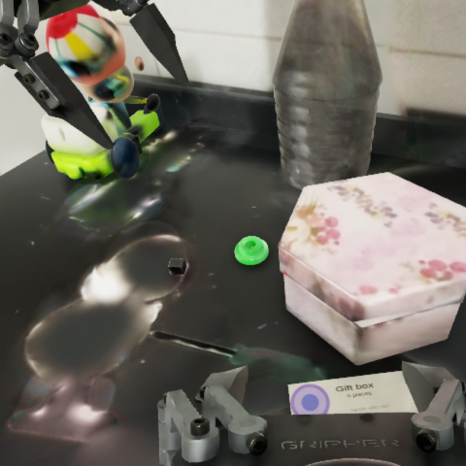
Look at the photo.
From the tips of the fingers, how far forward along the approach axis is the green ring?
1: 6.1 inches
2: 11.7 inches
1: 6.1 inches
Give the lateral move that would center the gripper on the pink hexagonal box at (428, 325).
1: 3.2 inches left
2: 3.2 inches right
2: 3.2 inches right
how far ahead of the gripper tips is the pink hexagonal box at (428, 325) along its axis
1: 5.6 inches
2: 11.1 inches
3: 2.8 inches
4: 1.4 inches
3: 2.8 inches
